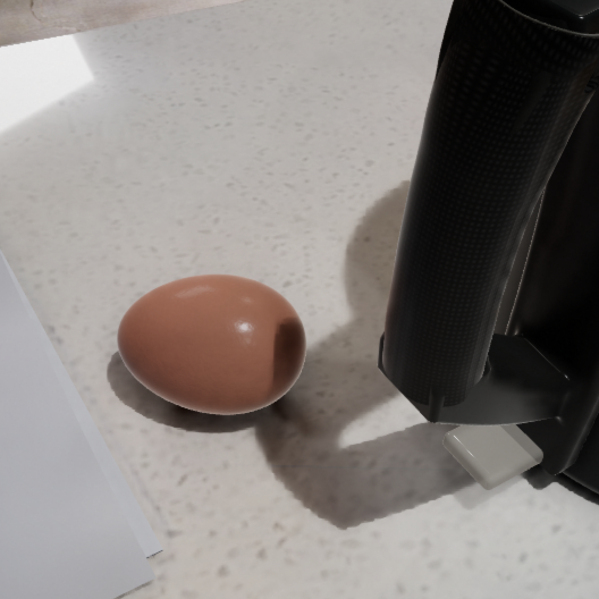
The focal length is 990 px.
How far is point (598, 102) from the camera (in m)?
0.227
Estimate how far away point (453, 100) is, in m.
0.190
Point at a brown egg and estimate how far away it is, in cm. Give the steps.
Location: (208, 332)
Edge pixels: (117, 344), (306, 344)
Apparent size = 306 - 117 = 189 px
Actual size ≈ 5.9 cm
Depth = focal length · actual size / apparent size = 990 · 5.9 / 189 = 30.9 cm
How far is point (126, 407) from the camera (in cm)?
32.9
